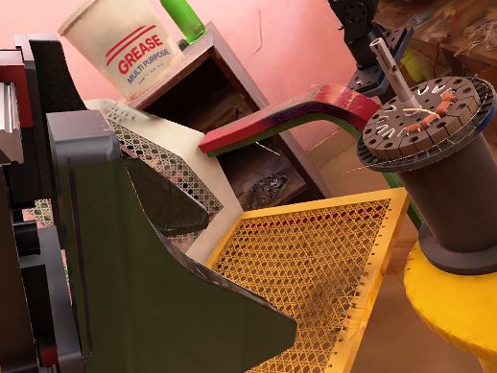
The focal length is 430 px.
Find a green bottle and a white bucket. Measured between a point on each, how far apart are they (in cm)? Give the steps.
Green bottle: at (173, 7), depth ≈ 139.2 cm
White bucket: at (151, 49), depth ≈ 121.7 cm
Gap across the image ≈ 20.2 cm
Depth gap = 139.2 − 121.7 = 17.5 cm
Total distance = √(gap across the image² + depth gap²) = √(20.2² + 17.5²) = 26.7 cm
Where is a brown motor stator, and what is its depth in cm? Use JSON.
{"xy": [452, 107], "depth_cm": 46.3}
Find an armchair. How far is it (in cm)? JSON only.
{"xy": [232, 220], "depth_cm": 97.7}
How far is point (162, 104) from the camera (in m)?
1.796
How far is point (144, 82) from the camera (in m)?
1.246
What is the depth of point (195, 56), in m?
1.165
